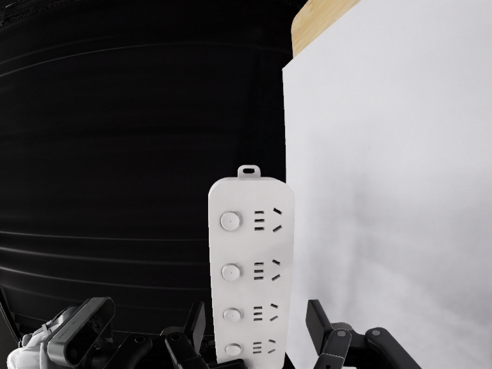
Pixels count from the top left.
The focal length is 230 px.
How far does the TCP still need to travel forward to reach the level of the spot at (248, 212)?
0.028 m
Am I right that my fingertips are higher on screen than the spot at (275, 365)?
yes
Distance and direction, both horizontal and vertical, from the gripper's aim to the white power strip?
0.007 m to the right, then 0.010 m up
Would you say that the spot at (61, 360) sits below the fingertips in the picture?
yes
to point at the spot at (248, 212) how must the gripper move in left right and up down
0.005 m to the left, then 0.066 m up
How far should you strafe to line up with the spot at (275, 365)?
0.022 m to the right
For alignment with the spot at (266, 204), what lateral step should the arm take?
0.008 m to the right
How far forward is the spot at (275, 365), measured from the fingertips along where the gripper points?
0.027 m
